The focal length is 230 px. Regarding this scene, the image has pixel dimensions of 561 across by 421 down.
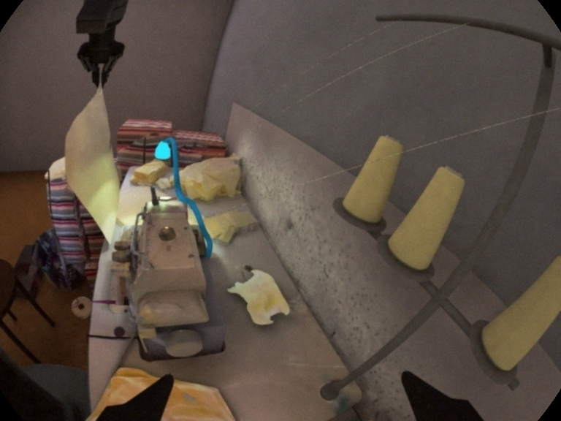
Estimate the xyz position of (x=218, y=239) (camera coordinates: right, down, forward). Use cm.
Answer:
(-19.4, 9.1, 69.9)

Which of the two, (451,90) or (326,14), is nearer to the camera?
(451,90)

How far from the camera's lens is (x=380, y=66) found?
15.04 inches

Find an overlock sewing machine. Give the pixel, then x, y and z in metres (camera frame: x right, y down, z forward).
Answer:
(173, 297), at (-0.171, 0.139, 0.322)

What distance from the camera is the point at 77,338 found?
707 mm

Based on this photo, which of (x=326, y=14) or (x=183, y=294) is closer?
(x=183, y=294)

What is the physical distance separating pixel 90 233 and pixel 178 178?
0.858 meters

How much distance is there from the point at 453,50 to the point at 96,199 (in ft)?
2.583

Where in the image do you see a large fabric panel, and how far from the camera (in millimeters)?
(96,189), 414 millimeters

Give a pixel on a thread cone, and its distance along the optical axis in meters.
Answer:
[504,339], 0.115 meters

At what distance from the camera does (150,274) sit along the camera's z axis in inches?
11.72

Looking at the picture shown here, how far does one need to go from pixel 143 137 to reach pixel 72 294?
102.0cm

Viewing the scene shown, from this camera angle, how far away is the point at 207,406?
0.274 meters

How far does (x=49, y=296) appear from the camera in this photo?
0.784 metres

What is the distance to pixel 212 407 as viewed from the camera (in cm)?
27.7

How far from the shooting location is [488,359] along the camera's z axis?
4.83 inches

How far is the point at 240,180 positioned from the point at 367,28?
797 millimetres

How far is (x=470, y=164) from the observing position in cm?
25.2

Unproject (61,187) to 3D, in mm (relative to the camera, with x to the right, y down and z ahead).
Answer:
(-971, -102, 683)

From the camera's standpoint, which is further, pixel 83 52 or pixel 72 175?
pixel 72 175
